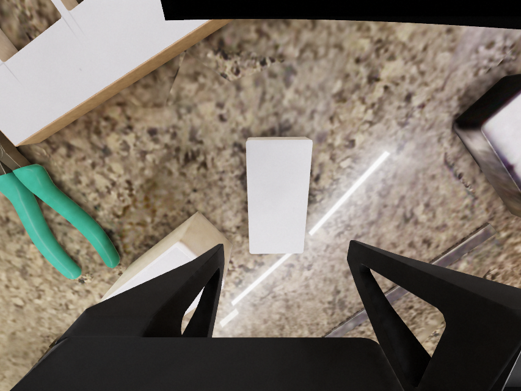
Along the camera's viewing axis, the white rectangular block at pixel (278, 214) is 17.2 centimeters out.
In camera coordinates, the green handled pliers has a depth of 16.1 centimeters.
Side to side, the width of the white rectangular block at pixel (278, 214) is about 4.9 centimeters.
